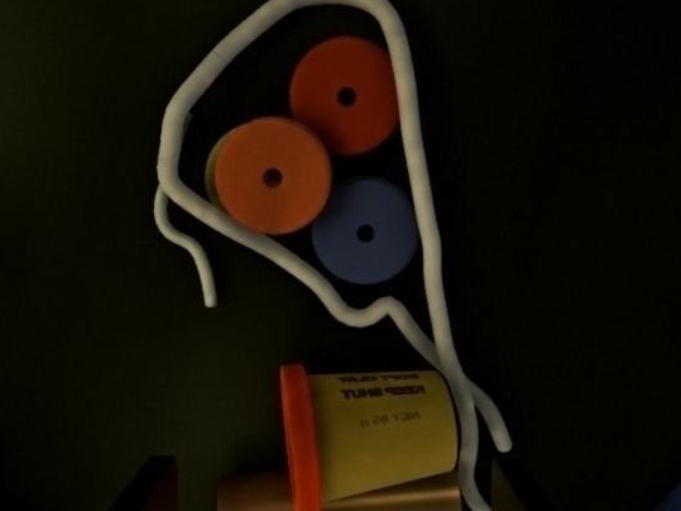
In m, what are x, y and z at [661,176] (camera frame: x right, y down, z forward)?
(0.112, -0.028, 0.218)

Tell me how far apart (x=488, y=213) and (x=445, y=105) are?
4.1 cm

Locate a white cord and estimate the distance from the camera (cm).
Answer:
(465, 400), 21.9 cm

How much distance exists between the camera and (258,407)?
0.240 metres

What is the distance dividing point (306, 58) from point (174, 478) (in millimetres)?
129

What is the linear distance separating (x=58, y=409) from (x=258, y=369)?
0.080 meters

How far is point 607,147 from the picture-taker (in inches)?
8.47

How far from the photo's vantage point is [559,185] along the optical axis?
21.8cm

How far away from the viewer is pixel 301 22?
0.204m

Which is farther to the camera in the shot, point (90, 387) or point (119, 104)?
point (90, 387)

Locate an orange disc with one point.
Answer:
[292,192]

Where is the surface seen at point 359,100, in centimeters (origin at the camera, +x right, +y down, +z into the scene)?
(0.6, -5.0, 19.9)

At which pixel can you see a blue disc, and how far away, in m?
(348, 203), 0.208 m

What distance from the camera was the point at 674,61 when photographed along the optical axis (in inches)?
8.19

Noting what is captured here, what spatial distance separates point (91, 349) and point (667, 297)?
21.6 cm

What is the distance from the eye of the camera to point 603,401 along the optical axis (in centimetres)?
24.1

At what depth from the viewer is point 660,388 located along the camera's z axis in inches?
9.42

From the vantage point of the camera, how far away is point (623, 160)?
216mm

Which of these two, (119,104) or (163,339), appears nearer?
(119,104)
